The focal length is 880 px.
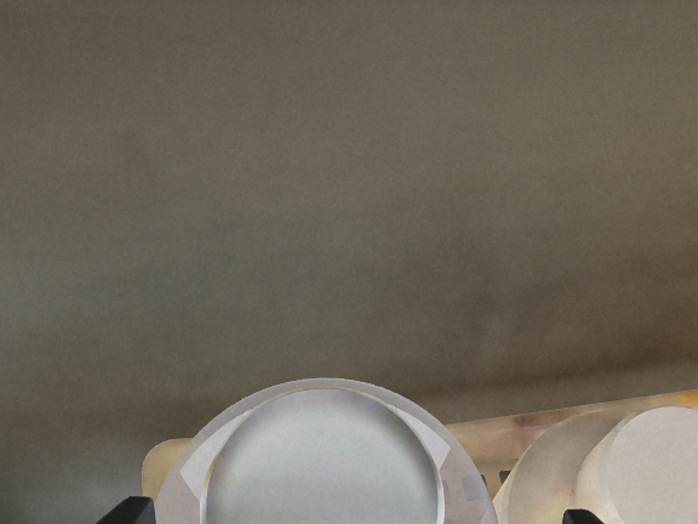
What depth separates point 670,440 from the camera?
0.17 metres

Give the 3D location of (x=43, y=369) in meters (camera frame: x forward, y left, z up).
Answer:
(0.259, 0.089, -0.031)

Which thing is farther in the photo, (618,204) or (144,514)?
(618,204)

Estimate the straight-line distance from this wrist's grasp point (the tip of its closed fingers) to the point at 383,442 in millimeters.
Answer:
14

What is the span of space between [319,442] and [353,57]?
0.07 m

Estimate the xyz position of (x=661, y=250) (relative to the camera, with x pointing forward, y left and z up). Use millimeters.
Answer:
(246, -88, 3)

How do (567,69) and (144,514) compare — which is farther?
(567,69)

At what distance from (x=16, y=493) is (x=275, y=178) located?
0.796 ft

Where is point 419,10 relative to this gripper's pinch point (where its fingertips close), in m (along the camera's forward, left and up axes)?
(0.041, -0.011, 0.077)

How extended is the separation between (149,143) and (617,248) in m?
0.13

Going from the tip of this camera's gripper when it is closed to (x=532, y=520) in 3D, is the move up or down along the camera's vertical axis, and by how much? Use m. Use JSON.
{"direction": "down", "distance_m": 0.024}

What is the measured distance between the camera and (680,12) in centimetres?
15.9

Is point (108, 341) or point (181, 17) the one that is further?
point (108, 341)

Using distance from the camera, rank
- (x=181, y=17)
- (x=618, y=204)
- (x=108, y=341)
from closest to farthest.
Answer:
1. (x=181, y=17)
2. (x=618, y=204)
3. (x=108, y=341)

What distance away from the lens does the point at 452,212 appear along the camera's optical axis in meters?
0.21

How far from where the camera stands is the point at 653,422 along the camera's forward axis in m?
0.18

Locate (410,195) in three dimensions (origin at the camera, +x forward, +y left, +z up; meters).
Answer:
(0.202, -0.014, 0.015)

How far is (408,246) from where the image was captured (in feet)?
0.73

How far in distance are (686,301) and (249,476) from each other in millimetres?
209

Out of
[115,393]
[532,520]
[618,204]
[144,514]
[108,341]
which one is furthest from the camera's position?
[115,393]

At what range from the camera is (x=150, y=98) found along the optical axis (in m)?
0.16

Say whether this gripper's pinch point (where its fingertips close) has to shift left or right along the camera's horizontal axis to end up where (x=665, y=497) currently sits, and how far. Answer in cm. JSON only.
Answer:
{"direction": "right", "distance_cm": 6.1}

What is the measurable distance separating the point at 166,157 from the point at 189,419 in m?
0.16

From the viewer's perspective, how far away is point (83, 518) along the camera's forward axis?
1.369 feet

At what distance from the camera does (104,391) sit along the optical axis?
281 mm

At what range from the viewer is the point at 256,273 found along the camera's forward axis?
8.86 inches
